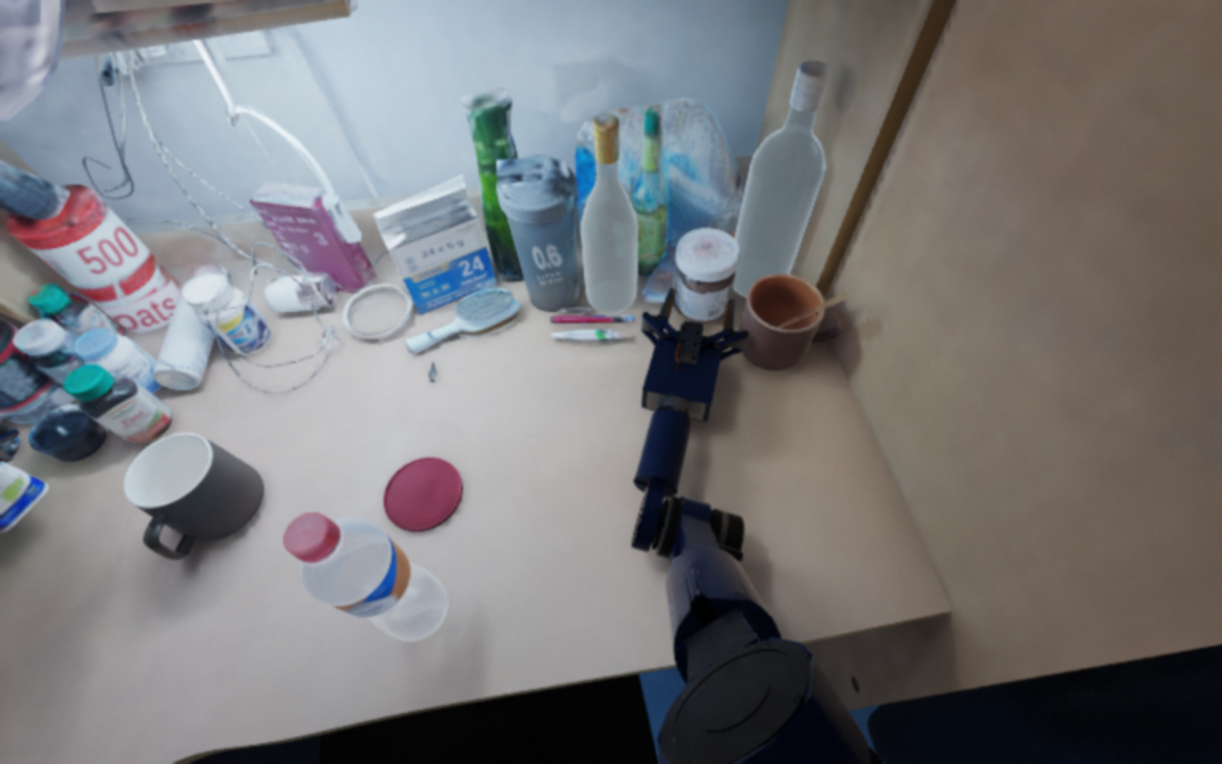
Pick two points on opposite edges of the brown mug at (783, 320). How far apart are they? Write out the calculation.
Physical size ≈ 11.2 cm
Edges: (757, 281), (806, 353)
Size in pixels = √((806 - 757)² + (353 - 281)²) = 87 px
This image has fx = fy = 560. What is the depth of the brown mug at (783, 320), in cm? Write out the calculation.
Depth = focal length · physical size / size in pixels = 560 · 11.2 / 87 = 72.1 cm
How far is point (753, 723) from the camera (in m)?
0.21
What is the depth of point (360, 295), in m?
0.83
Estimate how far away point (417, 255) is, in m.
0.74
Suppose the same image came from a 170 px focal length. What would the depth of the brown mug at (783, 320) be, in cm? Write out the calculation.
Depth = focal length · physical size / size in pixels = 170 · 11.2 / 87 = 21.9 cm
